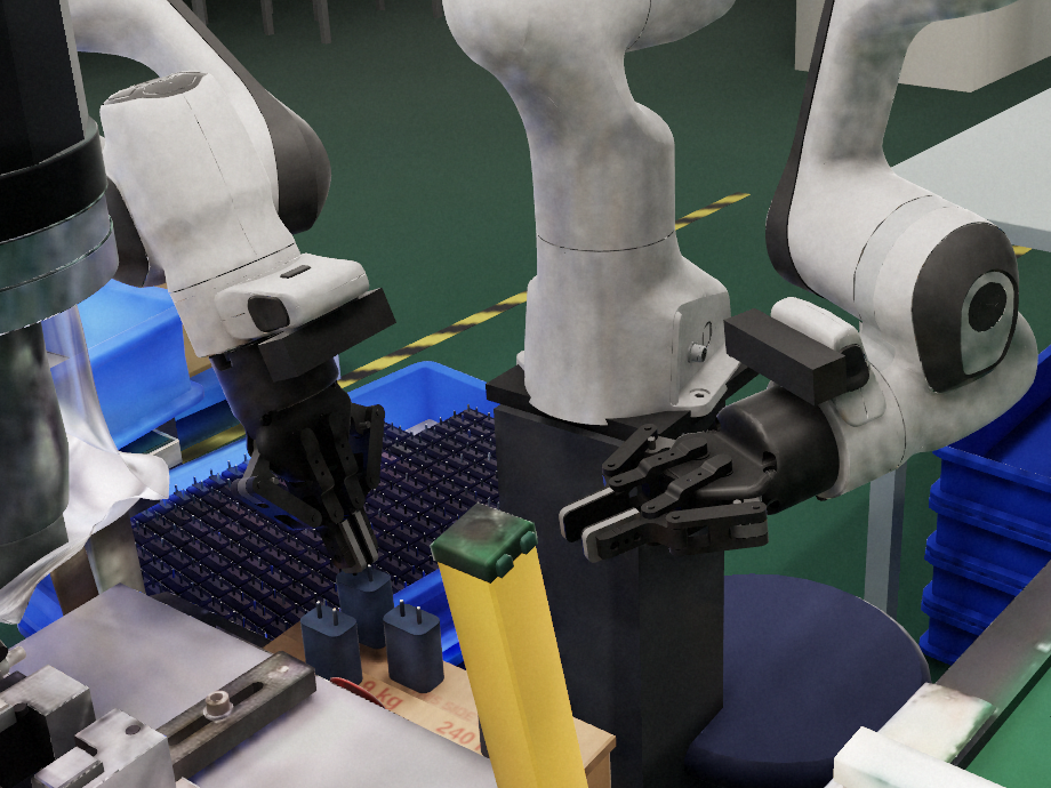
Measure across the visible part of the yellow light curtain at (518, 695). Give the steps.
Physical size ≈ 4.1 cm
Opposite edges: (476, 706), (565, 684)
Size in pixels = √((565 − 476)² + (706 − 684)²) = 92 px
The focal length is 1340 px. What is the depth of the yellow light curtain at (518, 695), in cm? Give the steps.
Depth = focal length × physical size / size in pixels = 1340 × 4.1 / 92 = 59.7 cm
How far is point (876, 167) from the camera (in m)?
0.906
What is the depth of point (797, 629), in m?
1.369
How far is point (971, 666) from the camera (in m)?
0.804
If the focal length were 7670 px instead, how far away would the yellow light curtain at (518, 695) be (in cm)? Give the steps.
Depth = focal length × physical size / size in pixels = 7670 × 4.1 / 92 = 341.8 cm
